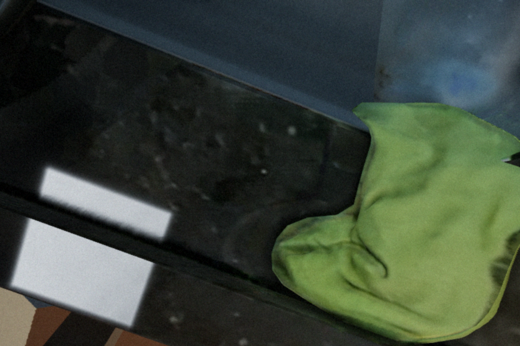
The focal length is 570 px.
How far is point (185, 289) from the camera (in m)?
0.310
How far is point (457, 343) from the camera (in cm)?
33.6
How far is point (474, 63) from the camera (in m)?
0.426
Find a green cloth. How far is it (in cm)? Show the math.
Position in the image: (449, 180)
Opposite edges: (360, 327), (468, 112)
Size in pixels = √((468 - 360)² + (327 - 112)²) = 241 px
Actual size ≈ 13.5 cm
Depth = focal length · actual size / size in pixels = 570 · 13.5 / 241 = 31.9 cm
